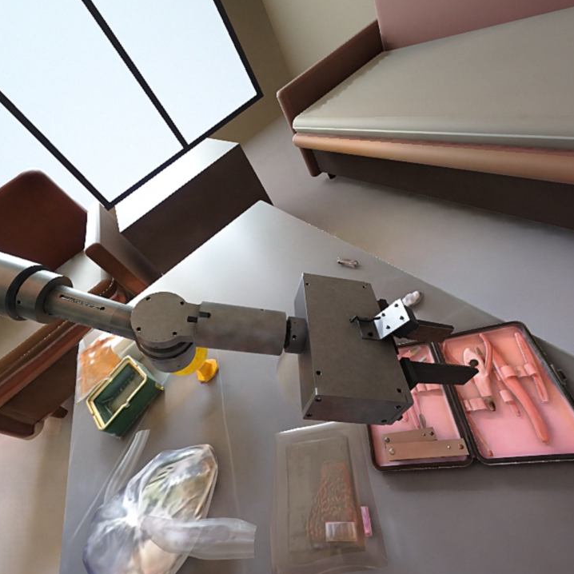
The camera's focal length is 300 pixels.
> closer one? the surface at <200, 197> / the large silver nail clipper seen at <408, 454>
large silver nail clipper seen at <408, 454>
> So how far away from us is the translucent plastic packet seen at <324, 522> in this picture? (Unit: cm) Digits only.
31.8
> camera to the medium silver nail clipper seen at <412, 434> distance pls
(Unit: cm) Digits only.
33.6
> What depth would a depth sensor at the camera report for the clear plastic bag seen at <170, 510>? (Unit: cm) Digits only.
35.7
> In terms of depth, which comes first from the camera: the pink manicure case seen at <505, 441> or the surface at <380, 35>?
pink manicure case seen at <505, 441>
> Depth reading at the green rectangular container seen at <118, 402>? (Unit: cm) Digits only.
58.6
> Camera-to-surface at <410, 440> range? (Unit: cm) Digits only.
33.3
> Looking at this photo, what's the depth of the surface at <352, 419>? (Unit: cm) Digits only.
25.8
